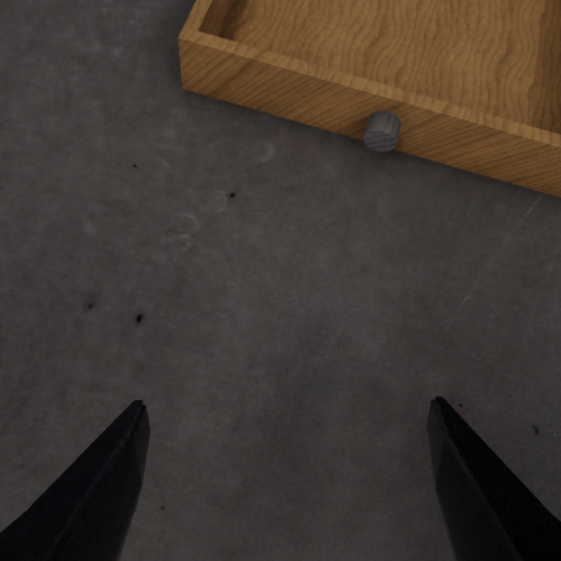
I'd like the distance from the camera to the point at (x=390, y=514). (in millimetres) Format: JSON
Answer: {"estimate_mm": 269}
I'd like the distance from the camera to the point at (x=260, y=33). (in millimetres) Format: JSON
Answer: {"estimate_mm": 368}
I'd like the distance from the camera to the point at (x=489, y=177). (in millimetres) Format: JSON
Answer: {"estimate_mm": 346}
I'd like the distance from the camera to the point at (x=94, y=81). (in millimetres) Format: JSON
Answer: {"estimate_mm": 348}
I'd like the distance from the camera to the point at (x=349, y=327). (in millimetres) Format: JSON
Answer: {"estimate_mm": 302}
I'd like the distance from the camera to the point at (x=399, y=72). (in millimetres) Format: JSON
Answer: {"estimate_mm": 366}
